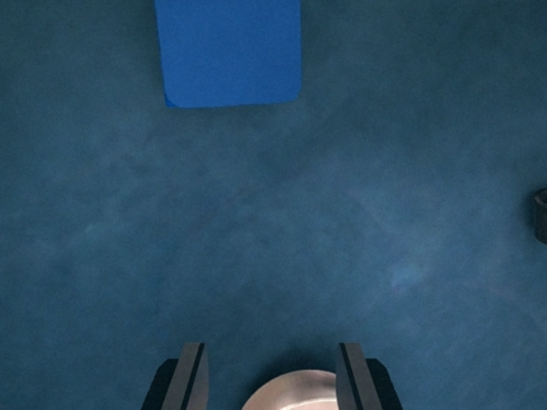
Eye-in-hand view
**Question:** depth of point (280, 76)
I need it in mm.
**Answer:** The camera is 205 millimetres from point (280, 76).

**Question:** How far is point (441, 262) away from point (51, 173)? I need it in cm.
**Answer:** That's roughly 25.3 centimetres.

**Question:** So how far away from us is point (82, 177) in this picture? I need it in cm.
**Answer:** Maybe 26.2 centimetres.

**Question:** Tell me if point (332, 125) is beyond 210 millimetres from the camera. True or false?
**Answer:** True

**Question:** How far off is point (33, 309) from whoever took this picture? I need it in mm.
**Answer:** 282 millimetres.

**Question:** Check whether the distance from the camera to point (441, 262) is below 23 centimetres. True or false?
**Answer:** False

